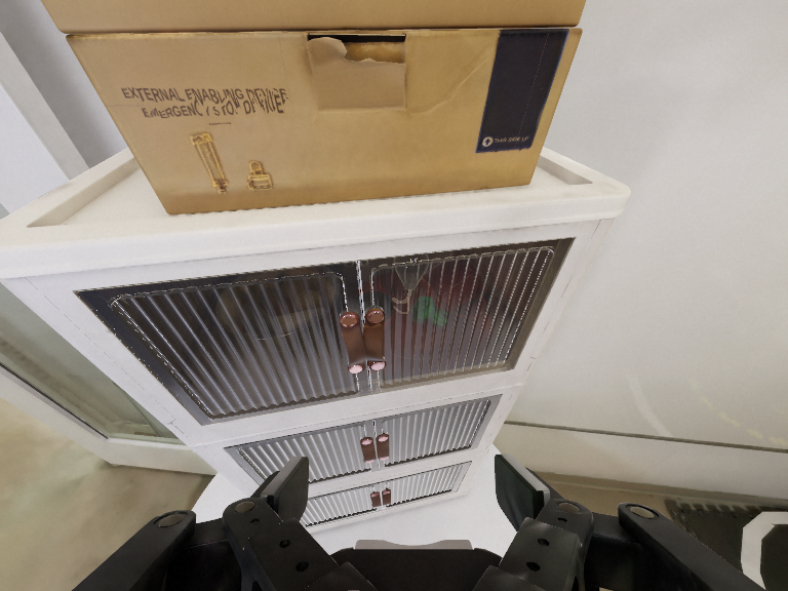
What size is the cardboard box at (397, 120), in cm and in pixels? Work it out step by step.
Real span ≈ 31.1 cm
Endpoints: (115, 124), (552, 118)
Span in pixels = √((552 − 115)² + (124 − 118)²) = 437 px
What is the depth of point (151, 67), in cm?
16.6
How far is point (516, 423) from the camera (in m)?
1.08
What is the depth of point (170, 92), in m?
0.17
